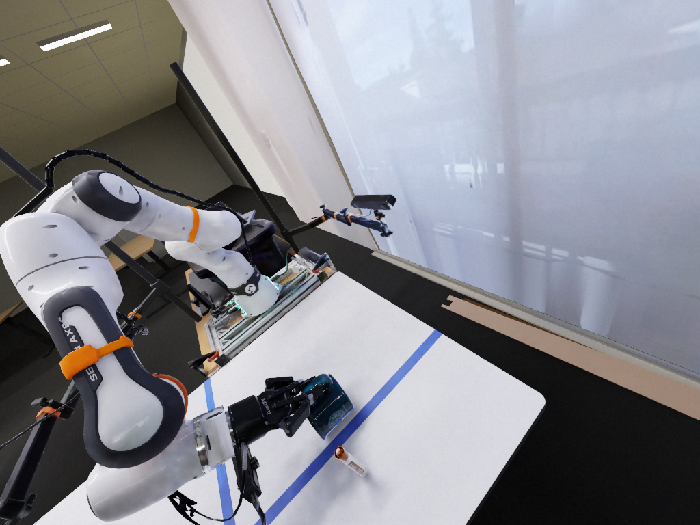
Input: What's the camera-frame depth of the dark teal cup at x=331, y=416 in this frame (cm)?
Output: 54.0
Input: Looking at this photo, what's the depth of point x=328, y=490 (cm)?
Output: 50.5
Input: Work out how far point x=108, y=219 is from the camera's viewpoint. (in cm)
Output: 47.7
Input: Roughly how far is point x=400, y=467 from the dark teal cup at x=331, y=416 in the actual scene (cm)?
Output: 16.1
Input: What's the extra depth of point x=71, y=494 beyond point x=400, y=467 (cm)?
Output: 26.3
